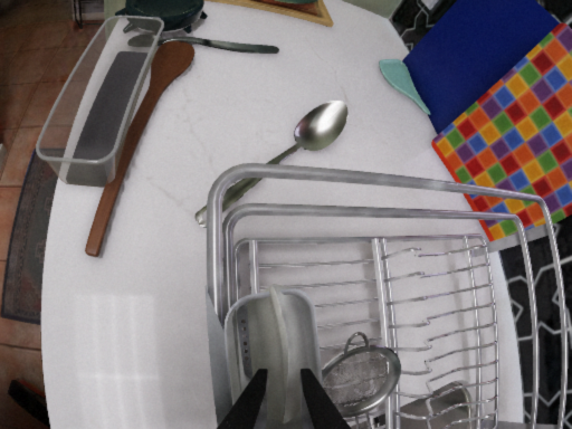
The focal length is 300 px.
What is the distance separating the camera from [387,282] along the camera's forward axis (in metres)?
0.28

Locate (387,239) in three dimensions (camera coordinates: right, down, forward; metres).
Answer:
(0.105, 0.026, 0.295)

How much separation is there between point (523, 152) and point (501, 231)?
13.9cm

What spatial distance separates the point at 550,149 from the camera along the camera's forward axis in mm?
295

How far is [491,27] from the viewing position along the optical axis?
1.162ft

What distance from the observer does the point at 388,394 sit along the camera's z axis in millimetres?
216

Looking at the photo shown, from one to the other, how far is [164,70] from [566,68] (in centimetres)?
54.0

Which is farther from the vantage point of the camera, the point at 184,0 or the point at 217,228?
the point at 184,0

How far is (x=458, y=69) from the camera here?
0.43 metres

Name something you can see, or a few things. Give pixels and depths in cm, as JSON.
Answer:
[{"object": "dark metal utensil", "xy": [221, 45], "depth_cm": 38.1}, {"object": "small metal strainer", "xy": [366, 403], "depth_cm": 21.8}, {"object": "teal kitchenware", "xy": [396, 79], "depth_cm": 51.4}, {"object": "silver wire dish rack", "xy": [218, 258], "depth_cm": 14.4}, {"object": "large metal spoon", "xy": [313, 129], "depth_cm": 36.7}, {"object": "wooden utensil", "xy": [164, 62], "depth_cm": 32.9}]

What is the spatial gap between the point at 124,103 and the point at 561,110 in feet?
1.86

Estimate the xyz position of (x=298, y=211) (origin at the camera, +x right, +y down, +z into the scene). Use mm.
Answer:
(9, -2, 209)

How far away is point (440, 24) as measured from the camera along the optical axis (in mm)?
456

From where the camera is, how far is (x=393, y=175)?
192 millimetres

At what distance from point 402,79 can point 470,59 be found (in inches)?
6.00

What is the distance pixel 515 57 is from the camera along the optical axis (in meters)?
0.33

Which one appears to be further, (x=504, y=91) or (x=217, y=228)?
(x=504, y=91)

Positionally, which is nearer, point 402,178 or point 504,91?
point 402,178
